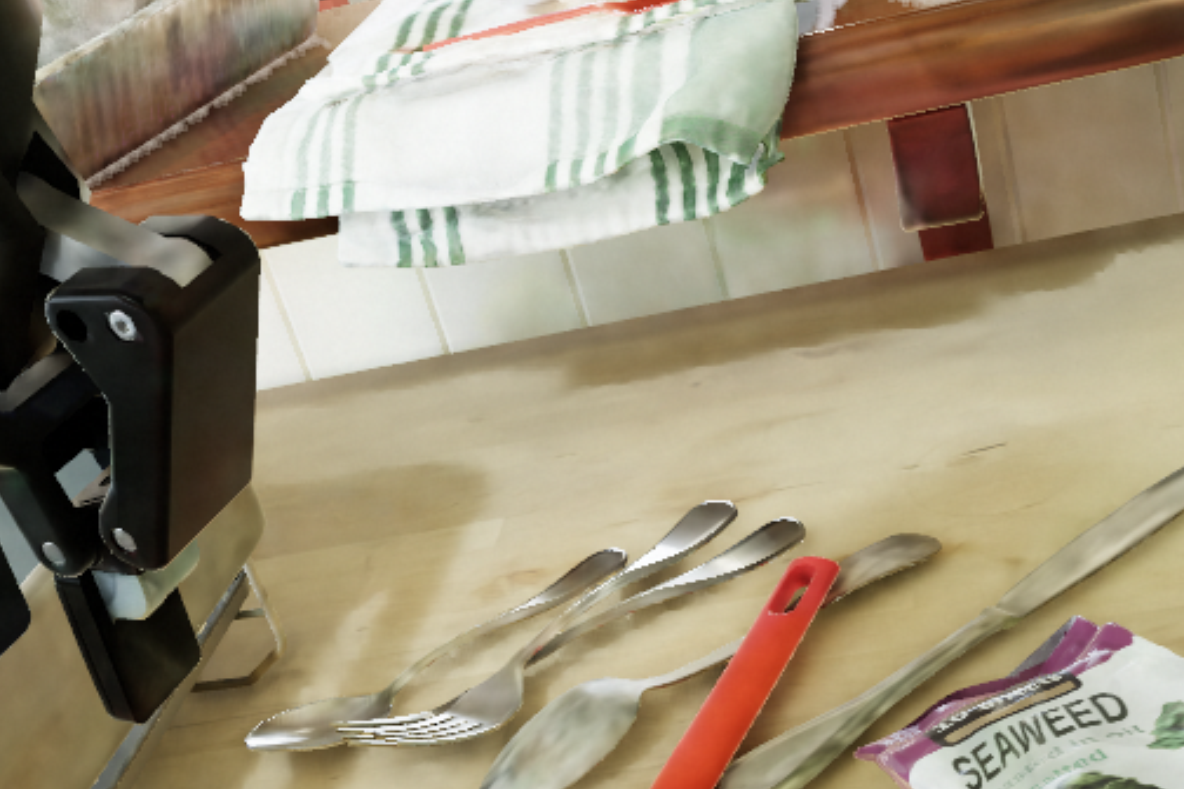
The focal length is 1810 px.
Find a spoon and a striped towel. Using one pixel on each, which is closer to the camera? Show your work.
Spoon: at (595, 710), depth ≈ 60.2 cm
Striped towel: at (431, 156), depth ≈ 75.9 cm
Depths: 60.2 < 75.9
Closer: spoon
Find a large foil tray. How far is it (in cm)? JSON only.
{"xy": [191, 31], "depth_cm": 85.7}
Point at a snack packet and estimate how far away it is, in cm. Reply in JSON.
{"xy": [1171, 764], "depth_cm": 47.2}
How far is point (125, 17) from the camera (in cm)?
80.3
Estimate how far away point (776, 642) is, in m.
0.616
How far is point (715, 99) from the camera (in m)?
0.708
